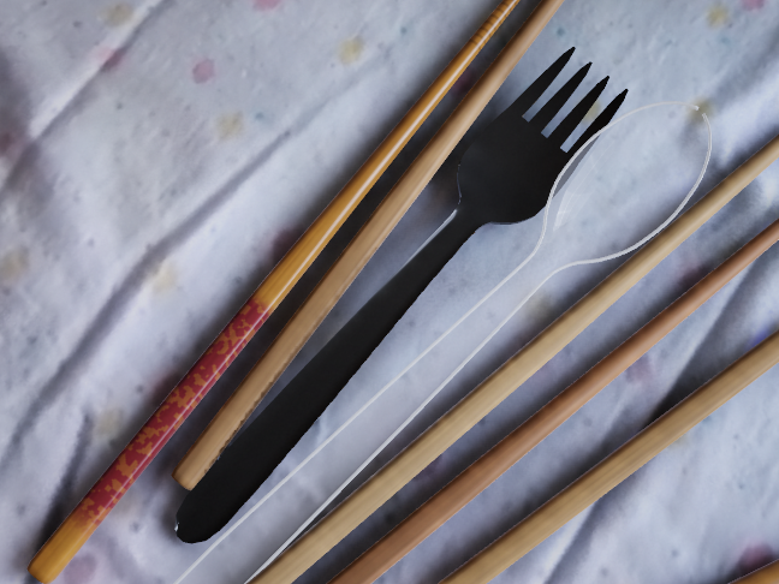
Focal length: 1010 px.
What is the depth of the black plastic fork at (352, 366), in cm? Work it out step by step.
Actual span ≈ 14.3 cm
Endpoints: (221, 529), (542, 133)
Span in pixels = √((542 - 221)² + (529 - 133)²) = 510 px
Distance = focal length × actual span / span in pixels = 1010 × 14.3 / 510 = 28.3 cm
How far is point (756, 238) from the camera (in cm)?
28.4
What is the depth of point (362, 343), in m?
0.268
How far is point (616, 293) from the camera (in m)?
0.277
